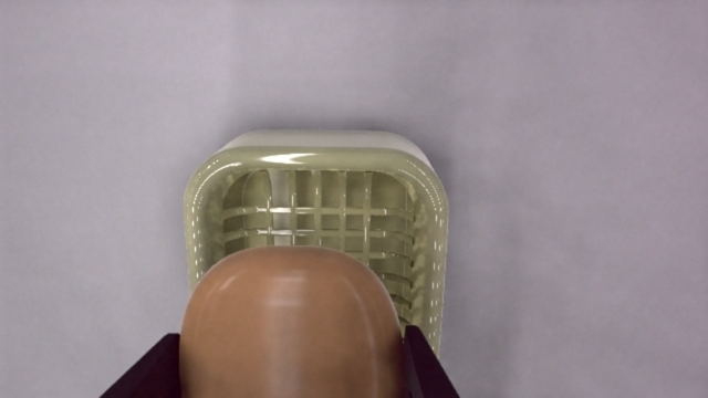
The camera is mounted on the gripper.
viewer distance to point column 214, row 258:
15.0 centimeters
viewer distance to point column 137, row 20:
15.5 centimeters
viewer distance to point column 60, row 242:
17.9 centimeters
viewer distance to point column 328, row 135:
15.5 centimeters
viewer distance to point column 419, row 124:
16.5 centimeters
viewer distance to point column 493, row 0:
15.2 centimeters
